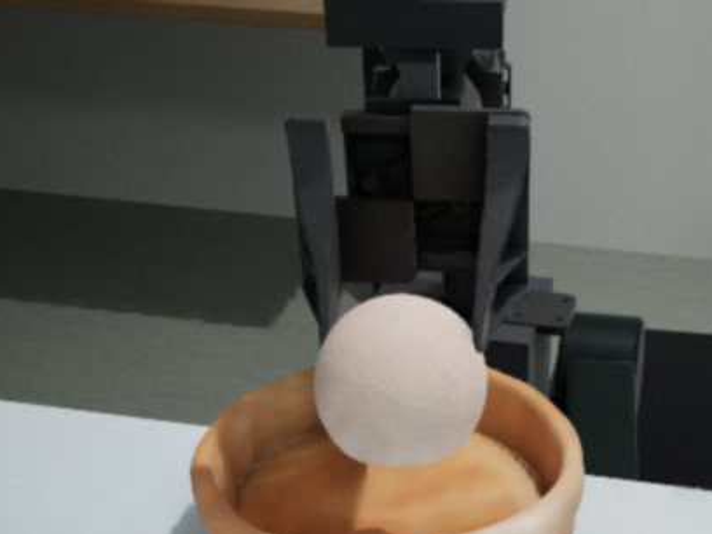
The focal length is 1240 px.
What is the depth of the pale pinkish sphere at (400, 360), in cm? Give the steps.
Actual size ≈ 8.3 cm
Endpoints: (400, 295), (400, 467)
Apparent size = 467 - 295 = 172 px
Depth = focal length × actual size / apparent size = 1240 × 8.3 / 172 = 59.8 cm
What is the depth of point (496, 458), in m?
0.802
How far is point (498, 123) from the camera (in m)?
0.611
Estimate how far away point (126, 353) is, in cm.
245.7
